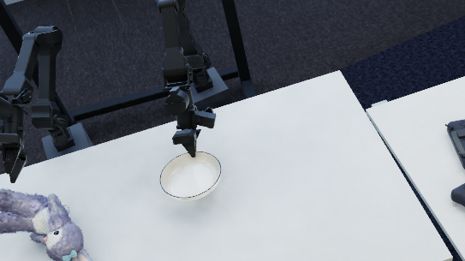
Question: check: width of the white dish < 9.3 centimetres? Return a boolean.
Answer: False

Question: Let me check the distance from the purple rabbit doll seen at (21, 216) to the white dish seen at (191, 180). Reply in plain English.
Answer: Around 48 centimetres.

